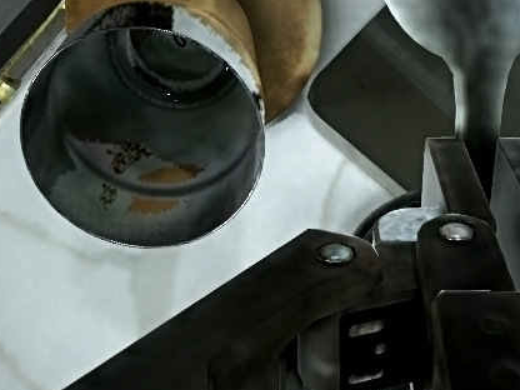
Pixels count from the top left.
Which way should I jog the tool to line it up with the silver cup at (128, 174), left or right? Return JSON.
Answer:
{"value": "left"}
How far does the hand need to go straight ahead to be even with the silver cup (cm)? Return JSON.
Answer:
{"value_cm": 10.6}
